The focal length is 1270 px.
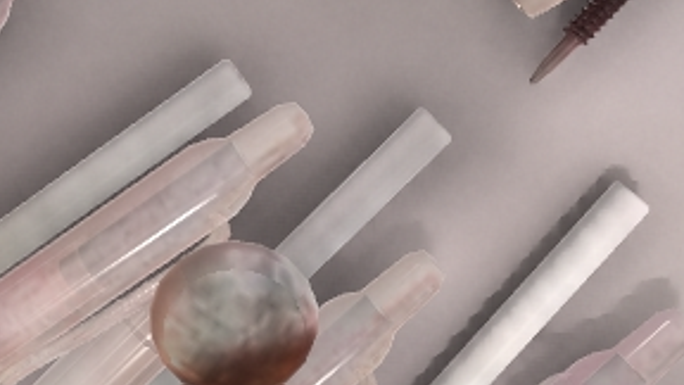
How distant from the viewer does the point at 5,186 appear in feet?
0.56

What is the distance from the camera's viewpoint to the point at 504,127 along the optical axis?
0.17m

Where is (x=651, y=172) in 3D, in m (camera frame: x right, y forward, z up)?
(0.042, 0.177, 0.003)

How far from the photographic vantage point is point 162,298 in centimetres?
12.6

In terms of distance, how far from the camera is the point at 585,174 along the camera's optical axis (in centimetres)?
17.7

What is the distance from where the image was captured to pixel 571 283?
0.17 metres

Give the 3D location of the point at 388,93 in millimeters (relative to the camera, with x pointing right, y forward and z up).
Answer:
(6, 171, 13)

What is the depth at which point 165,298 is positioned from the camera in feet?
0.41

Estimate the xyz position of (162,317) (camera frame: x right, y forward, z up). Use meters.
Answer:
(-0.018, 0.125, -0.012)

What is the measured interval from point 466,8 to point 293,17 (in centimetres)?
2.3

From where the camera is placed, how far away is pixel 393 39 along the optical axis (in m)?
0.17

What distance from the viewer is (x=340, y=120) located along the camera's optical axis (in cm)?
17.2

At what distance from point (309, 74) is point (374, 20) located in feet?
0.04

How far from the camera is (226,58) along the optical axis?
16.8 cm
